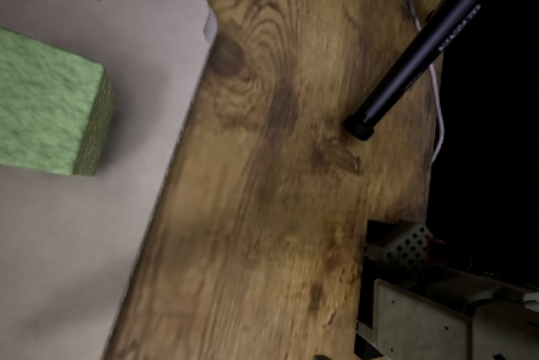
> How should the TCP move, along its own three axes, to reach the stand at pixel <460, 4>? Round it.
4 in to the right / 7 in up / 0 in forward
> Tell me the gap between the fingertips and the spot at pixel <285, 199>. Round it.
3 in
